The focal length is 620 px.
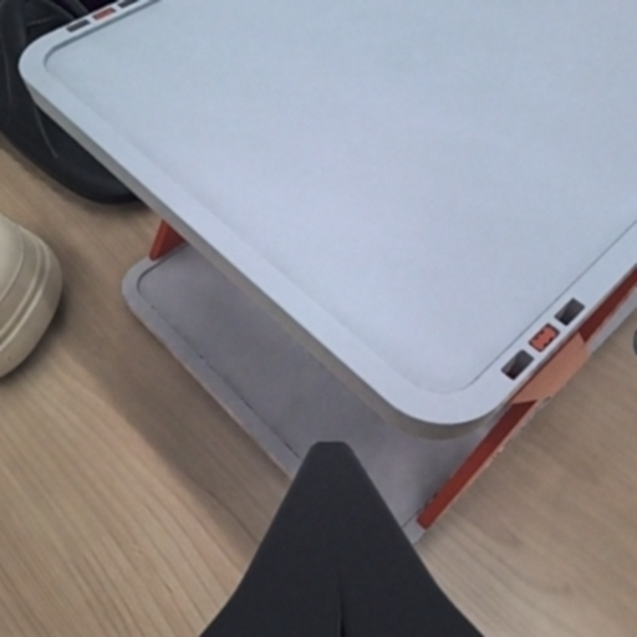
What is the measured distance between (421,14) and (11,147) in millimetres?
348

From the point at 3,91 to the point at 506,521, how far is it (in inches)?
19.03

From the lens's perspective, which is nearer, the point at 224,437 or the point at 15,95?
the point at 224,437

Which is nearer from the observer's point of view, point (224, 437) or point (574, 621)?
point (574, 621)

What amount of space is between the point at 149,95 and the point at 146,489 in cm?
20.2

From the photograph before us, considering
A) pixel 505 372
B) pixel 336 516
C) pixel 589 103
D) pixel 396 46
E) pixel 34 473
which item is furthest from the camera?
pixel 34 473

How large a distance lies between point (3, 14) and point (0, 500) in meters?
0.372

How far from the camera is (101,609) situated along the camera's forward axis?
0.299m

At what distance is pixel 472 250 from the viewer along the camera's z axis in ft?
0.659

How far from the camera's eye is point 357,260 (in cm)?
19.9

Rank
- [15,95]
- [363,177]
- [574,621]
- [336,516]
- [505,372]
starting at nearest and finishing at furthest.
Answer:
[336,516], [505,372], [363,177], [574,621], [15,95]

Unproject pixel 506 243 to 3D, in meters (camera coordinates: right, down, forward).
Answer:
(0.062, -0.025, 0.202)

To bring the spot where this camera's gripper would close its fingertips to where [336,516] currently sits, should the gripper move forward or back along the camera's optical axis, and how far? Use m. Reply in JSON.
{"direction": "back", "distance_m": 0.025}

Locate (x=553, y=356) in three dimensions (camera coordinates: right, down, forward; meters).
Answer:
(0.073, 0.012, 0.191)

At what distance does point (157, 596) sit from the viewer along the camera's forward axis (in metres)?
0.303

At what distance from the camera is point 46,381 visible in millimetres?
367

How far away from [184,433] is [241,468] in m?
0.039

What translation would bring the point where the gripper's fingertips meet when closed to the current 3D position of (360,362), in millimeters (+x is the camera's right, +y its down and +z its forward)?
(10, -8, 94)

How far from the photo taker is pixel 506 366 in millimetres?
179

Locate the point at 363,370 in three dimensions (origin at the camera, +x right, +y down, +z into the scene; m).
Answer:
(0.013, 0.015, 0.174)

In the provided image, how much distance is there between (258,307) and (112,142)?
17.1 cm

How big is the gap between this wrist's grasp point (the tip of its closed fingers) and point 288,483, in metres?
0.262

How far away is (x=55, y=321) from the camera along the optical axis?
39.0 cm

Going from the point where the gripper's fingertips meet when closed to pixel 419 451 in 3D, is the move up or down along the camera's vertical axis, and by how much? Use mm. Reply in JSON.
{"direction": "down", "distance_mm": 50}

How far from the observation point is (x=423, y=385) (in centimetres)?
17.4

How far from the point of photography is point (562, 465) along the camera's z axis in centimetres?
33.9

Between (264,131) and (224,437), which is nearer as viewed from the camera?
(264,131)
